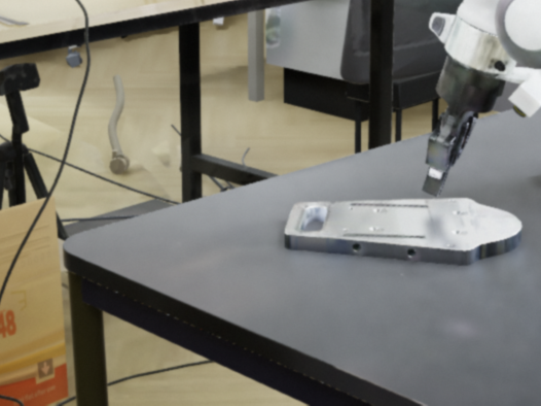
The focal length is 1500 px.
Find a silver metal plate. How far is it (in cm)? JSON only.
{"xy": [408, 221], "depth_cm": 180.8}
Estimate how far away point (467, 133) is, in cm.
183.8
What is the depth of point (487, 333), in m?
1.536
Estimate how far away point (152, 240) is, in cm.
178.7
